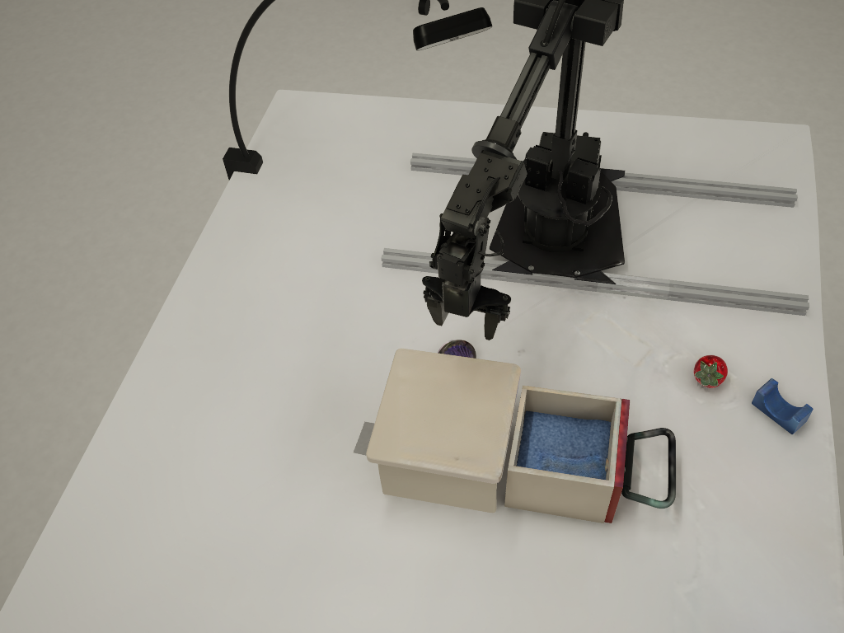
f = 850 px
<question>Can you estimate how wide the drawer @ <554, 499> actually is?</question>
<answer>186 millimetres</answer>
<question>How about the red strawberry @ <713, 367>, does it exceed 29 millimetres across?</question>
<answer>yes</answer>
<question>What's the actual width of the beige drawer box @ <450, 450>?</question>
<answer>148 millimetres</answer>
